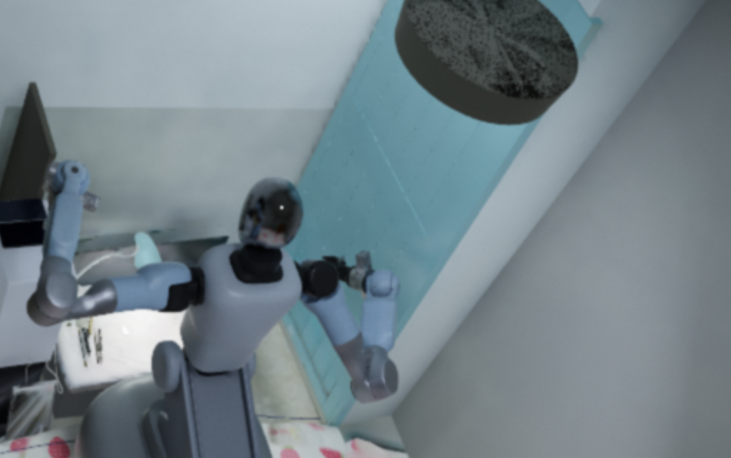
Query: distance from camera to the mint green desk lamp at (145, 251)?
Result: It's roughly 4.08 m from the lens.
Query: Distance of point (65, 126) from the lens?
Result: Somewhere near 3.98 m.
Query: Estimate how far from the lens point (557, 252) is.
Result: It's 3.92 m away.
Query: What's the camera's distance to point (52, 5)?
Result: Point (52, 5) sits about 3.58 m away.
Query: What's the distance to point (263, 440) from the camera position?
Result: Estimated at 4.05 m.
Query: Point (263, 440) and the mint green desk lamp at (145, 251): distance?
Result: Straight line: 0.68 m.
Query: Can you tell how far point (521, 254) is from the camera?
Result: It's about 4.06 m away.
